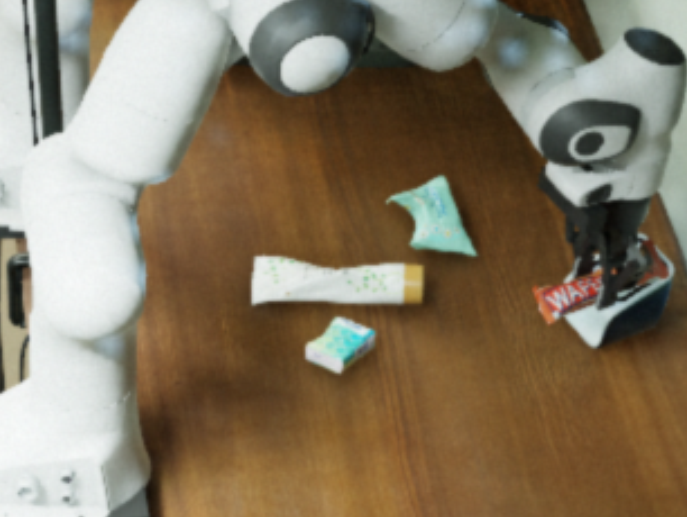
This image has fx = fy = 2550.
Q: Is the red packet at (573, 300) less than 400 cm from the camera? True or false?
A: true
Q: Which of the surface at (111, 509) and the teal packet at (438, 205) is at the greater distance from the camera?
A: the teal packet at (438, 205)
Q: Tell me how far into the scene the white tube bottle at (299, 282) sits, measured from the camera. (in centimetres)
A: approx. 303 cm
Q: From the teal packet at (438, 205), how far is the red packet at (573, 300) in centimetres?
A: approx. 35 cm
Q: Tell me how far it is between the surface at (21, 252) and the white tube bottle at (299, 282). (in centimetres)
A: approx. 34 cm
Q: Report the depth value at the surface at (194, 19). (in centimetres)
A: approx. 237 cm
